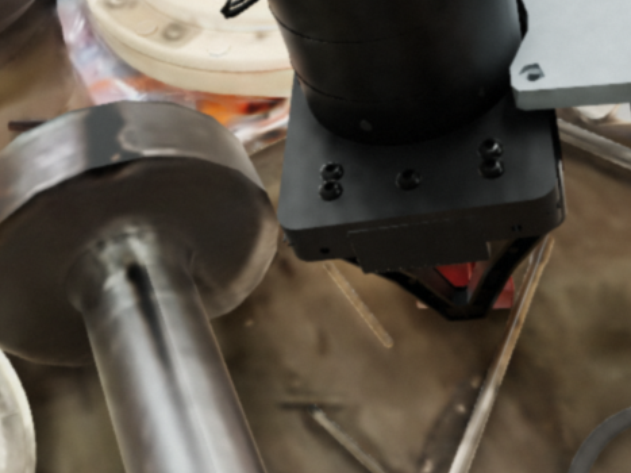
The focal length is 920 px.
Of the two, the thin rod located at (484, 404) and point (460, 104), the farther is the thin rod located at (484, 404).
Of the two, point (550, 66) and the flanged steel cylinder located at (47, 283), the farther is the flanged steel cylinder located at (47, 283).
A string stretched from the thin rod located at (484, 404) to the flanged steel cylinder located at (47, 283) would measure 13.7 centimetres.
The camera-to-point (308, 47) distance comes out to 21.2 centimetres.
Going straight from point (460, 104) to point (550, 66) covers 2.2 centimetres.
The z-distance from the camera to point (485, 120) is 22.3 centimetres.
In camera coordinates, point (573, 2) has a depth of 22.8 centimetres.
